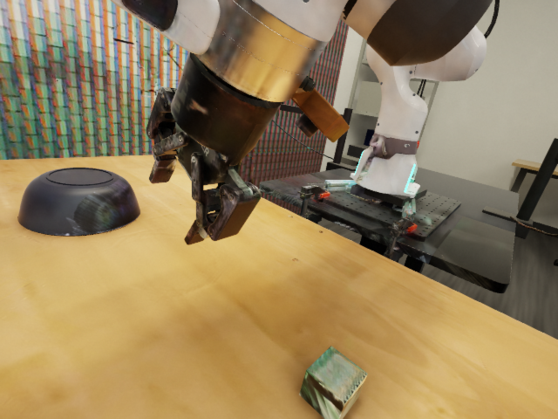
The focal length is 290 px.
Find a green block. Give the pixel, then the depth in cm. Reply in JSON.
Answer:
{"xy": [340, 381], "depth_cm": 23.3}

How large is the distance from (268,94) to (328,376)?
22.1 cm

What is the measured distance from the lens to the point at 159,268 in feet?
1.252

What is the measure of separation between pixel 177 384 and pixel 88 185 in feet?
1.107

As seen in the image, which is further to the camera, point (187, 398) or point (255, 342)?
point (255, 342)

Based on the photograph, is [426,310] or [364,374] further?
[426,310]

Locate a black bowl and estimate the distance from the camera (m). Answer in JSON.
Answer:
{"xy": [71, 197], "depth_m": 0.416}

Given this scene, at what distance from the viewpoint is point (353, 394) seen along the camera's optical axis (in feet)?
0.758

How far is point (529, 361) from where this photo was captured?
12.85 inches

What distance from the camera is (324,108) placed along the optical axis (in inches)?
9.77

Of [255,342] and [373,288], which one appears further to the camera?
[373,288]

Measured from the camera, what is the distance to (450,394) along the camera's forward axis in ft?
0.892

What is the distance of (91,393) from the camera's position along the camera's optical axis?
0.223 m

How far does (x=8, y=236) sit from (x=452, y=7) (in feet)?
1.812

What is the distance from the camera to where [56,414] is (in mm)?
206

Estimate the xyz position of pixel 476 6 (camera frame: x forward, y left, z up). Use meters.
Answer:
(0.199, -0.135, 0.139)

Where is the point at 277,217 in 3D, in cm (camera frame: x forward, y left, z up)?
(60.1, 0.3, -1.7)

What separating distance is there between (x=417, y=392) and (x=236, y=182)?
25.2cm

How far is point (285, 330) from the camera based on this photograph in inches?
12.38
